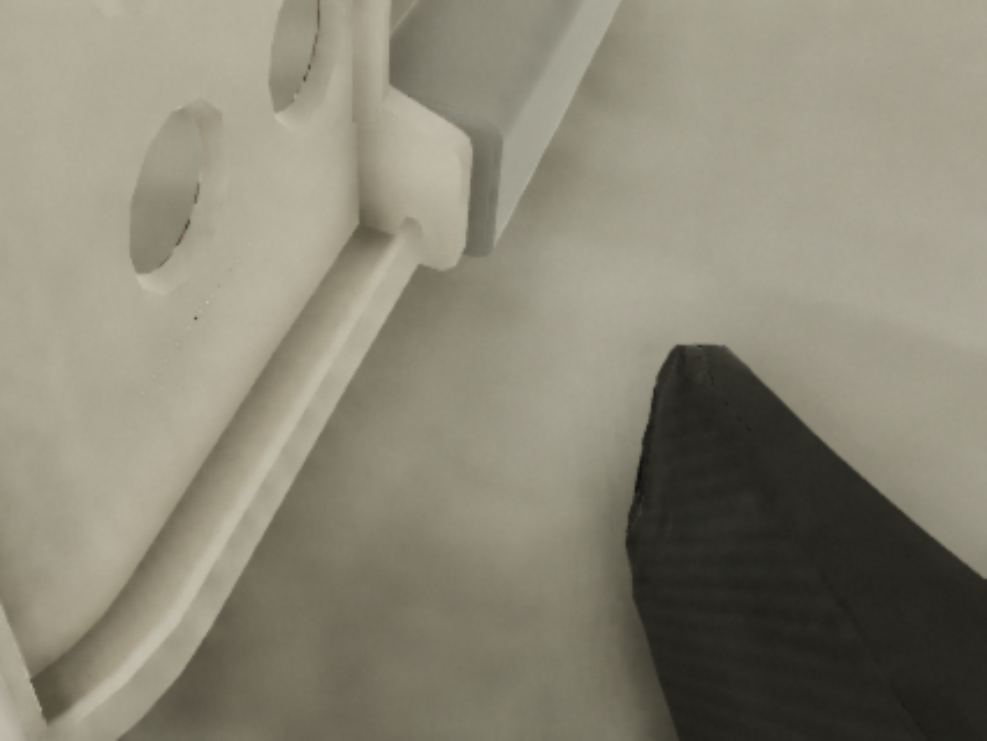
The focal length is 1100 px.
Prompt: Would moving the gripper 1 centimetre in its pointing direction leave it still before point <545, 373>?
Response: Yes.

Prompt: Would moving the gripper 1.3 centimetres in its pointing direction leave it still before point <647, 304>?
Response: Yes.

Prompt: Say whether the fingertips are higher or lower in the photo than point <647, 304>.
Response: Lower.

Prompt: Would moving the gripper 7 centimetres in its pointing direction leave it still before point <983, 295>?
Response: No.

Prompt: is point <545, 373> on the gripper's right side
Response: Yes.

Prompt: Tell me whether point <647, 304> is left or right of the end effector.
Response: right

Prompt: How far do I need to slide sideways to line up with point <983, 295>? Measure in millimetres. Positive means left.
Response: -69

